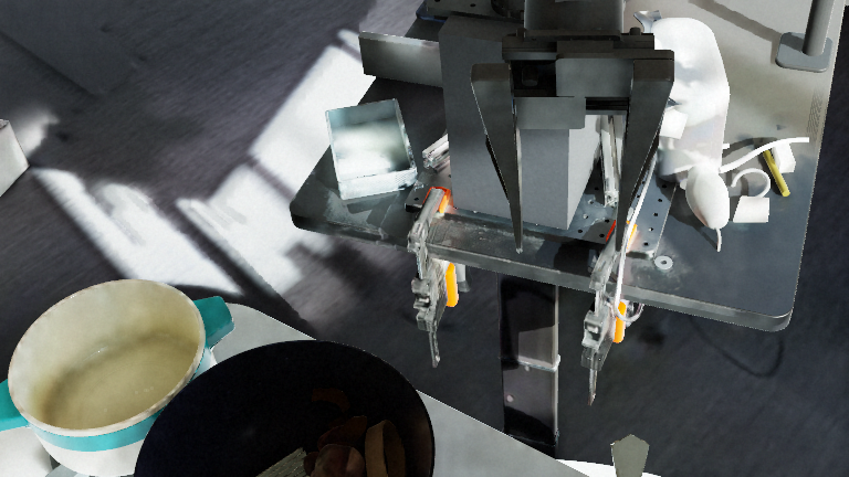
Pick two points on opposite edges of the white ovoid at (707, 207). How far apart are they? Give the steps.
Actual size ≈ 4.4 cm
Edges: (695, 215), (728, 194)
Size in pixels = √((728 − 695)² + (215 − 194)²) = 39 px
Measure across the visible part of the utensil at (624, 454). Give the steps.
Actual size ≈ 2.0 cm
Edges: (612, 454), (646, 454)
Size in pixels = 646 − 612 = 34 px
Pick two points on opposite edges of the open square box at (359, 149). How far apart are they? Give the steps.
Actual size ≈ 9.8 cm
Edges: (332, 155), (408, 141)
Size in pixels = √((408 − 332)² + (155 − 141)²) = 77 px
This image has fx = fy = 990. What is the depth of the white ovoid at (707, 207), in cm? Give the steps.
Distance = focal length × actual size ÷ size in pixels = 990 × 4.4 ÷ 39 = 111.7 cm
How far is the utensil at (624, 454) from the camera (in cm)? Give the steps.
Distance = focal length × actual size ÷ size in pixels = 990 × 2.0 ÷ 34 = 58.2 cm
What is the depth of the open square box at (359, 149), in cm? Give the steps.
Distance = focal length × actual size ÷ size in pixels = 990 × 9.8 ÷ 77 = 126.0 cm
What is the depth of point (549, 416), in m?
1.448
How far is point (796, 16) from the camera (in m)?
1.439
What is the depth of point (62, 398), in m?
0.682
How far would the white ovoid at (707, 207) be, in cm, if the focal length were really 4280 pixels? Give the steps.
Distance = focal length × actual size ÷ size in pixels = 4280 × 4.4 ÷ 39 = 482.9 cm
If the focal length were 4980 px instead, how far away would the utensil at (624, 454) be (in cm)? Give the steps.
Distance = focal length × actual size ÷ size in pixels = 4980 × 2.0 ÷ 34 = 292.9 cm
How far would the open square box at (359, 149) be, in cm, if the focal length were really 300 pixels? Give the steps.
Distance = focal length × actual size ÷ size in pixels = 300 × 9.8 ÷ 77 = 38.2 cm
